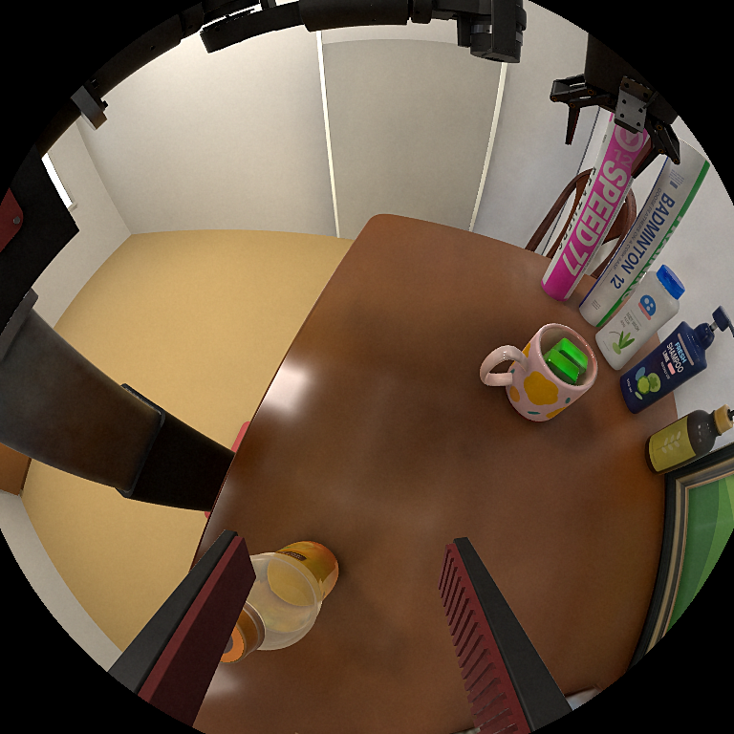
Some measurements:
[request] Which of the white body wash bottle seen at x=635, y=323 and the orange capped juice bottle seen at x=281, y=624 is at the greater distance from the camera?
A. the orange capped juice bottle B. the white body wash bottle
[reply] B
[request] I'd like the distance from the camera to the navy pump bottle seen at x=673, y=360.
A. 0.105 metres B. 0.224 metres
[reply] B
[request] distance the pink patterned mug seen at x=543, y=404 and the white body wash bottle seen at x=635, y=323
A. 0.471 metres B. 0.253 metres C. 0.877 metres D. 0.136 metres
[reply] B
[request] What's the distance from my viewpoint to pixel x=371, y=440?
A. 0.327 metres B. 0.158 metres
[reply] A
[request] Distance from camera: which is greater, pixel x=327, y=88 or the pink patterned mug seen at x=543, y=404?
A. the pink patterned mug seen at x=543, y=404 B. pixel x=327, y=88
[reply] B
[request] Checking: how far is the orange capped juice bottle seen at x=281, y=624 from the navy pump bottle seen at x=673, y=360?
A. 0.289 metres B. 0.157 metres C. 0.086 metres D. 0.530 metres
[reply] D
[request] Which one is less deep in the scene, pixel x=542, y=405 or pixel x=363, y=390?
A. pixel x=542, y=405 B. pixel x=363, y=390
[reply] A
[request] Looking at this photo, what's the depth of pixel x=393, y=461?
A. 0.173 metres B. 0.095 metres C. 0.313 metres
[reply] C
